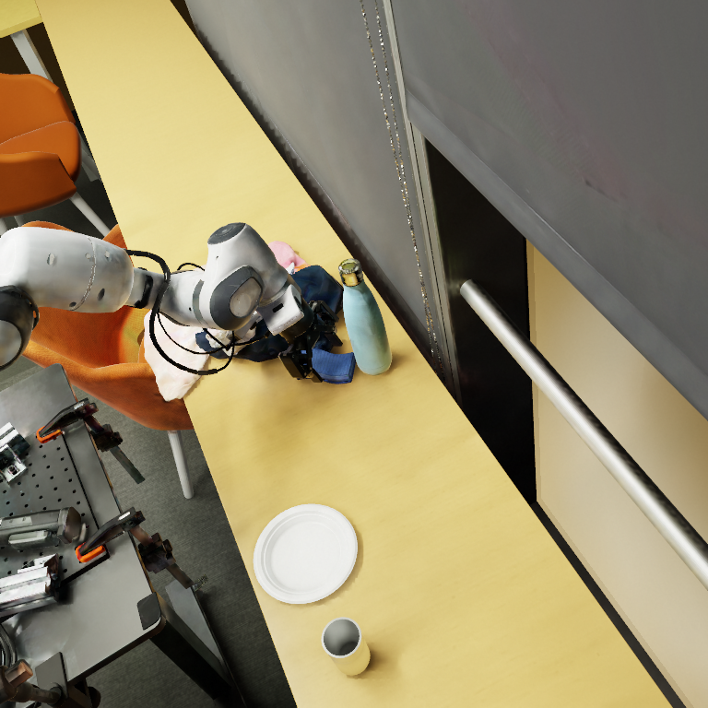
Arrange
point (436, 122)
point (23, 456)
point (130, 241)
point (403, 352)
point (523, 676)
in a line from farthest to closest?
point (130, 241), point (403, 352), point (23, 456), point (523, 676), point (436, 122)

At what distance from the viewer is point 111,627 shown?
1.070 meters

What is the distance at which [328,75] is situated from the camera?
1438 millimetres

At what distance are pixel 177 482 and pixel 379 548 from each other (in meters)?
1.237

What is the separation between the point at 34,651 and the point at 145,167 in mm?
1418

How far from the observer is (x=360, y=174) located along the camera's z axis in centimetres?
154.4

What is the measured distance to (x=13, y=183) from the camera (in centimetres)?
265.9

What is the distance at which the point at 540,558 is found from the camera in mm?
1187

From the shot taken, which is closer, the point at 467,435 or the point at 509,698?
the point at 509,698

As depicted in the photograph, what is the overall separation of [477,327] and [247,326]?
1.408ft

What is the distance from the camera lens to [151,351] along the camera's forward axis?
1.638 meters

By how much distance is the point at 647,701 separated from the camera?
1030mm

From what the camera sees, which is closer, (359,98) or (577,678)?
(577,678)

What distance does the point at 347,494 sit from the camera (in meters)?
1.327

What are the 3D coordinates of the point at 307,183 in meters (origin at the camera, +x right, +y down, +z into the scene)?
(-0.131, -0.478, 2.163)

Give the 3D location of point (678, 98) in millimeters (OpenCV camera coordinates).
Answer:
(232, -183, 550)

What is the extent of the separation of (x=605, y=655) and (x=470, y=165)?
27.52 inches

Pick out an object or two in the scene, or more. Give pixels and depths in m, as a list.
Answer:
- white plate (302, 549): 1.273 m
- metal cup (339, 630): 1.121 m
- light blue water bottle (359, 324): 1.373 m
